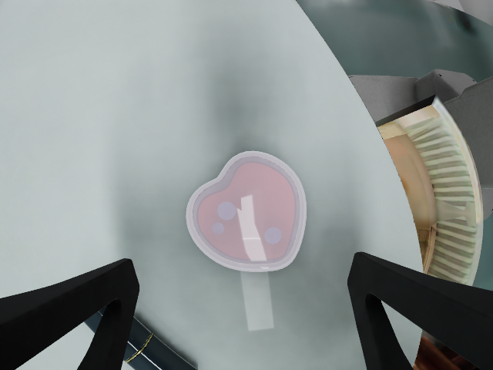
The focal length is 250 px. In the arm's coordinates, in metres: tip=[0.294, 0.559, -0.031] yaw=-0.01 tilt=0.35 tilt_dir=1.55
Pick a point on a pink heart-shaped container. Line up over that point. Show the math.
Pink heart-shaped container: at (266, 206)
Where the gripper would land: (242, 253)
Gap right in the image: about 0.011 m
Gap up in the image: about 0.020 m
Image right, in the arm's axes = (cos(yaw), sin(yaw)) = (cos(-0.01), sin(-0.01)) = (1.000, -0.010)
Image up, in the arm's axes = (-sin(yaw), cos(yaw)) = (0.010, 1.000)
Move = gap right * image right + gap up * image up = 0.011 * (1.000, -0.010) + 0.020 * (0.010, 1.000) = (0.011, 0.020) m
Goal = tip + move = (0.294, 0.559) + (0.011, 0.020) = (0.305, 0.579) m
Length of the move = sqrt(0.011^2 + 0.020^2) = 0.023 m
Lined up before moving (within 0.02 m)? 0.023 >= 0.02, so no
